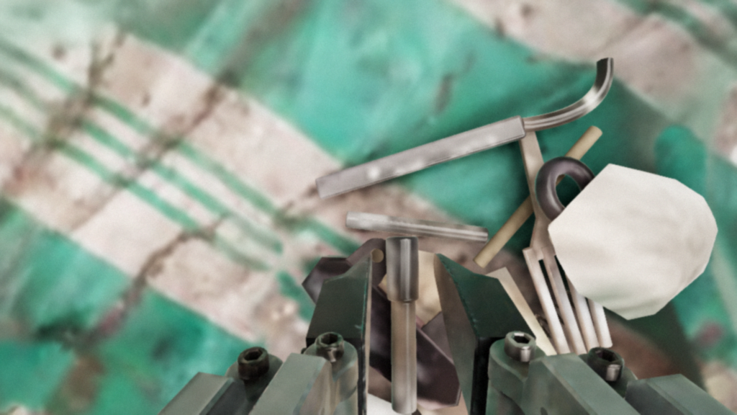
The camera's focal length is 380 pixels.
### Find the depth of the stone @ (635, 220). Give it in inches. Round it. Number only.
5

### What's the z-distance of the black ring @ (549, 171) from the camera in inches? Round it. Number only.
5

### Need depth of the stepped metal cylinder @ (405, 384) from the camera. Give it in inches. Round it. Number only.
5

### What's the distance from my viewpoint to the fork @ (529, 147) in inches? Round it. Number only.
6

### Report the depth value at the twig @ (503, 238). Give it in inches. Round it. Number only.
6

